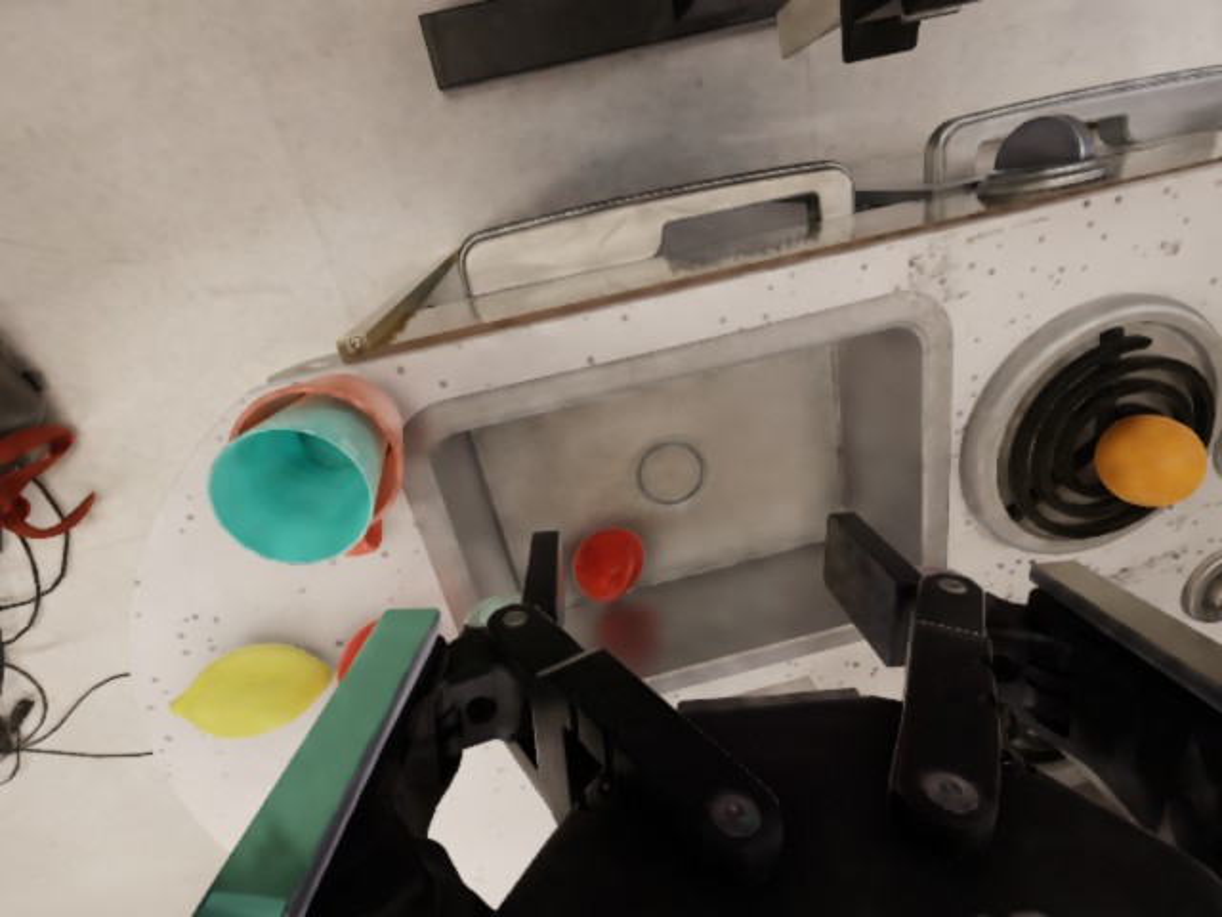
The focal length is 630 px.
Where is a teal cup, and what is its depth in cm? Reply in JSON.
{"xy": [312, 469], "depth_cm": 25.2}
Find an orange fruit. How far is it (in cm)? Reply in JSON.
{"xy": [1131, 467], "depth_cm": 27.4}
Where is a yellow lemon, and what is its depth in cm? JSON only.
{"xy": [222, 707], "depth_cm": 26.1}
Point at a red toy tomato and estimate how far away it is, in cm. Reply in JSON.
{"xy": [621, 562], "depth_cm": 34.1}
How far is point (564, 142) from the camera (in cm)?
73.3
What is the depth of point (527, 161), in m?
0.735
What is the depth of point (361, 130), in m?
0.700
